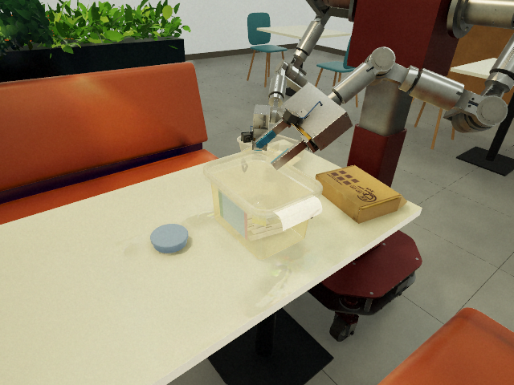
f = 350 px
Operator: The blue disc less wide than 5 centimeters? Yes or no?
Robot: No.
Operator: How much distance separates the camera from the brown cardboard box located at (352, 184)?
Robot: ~100.6 centimeters.
